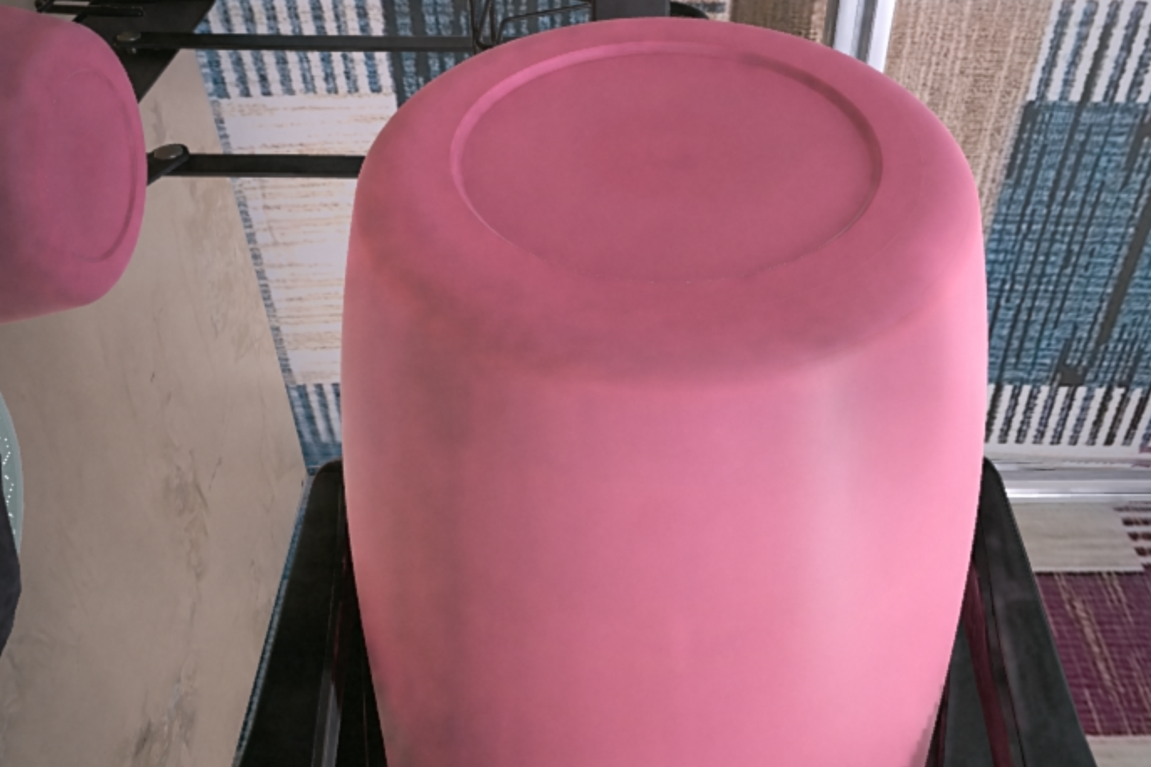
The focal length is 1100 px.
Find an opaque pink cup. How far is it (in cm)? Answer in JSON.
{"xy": [687, 230], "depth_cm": 9.5}
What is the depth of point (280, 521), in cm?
78.7
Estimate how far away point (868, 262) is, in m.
0.090
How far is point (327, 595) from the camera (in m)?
0.131
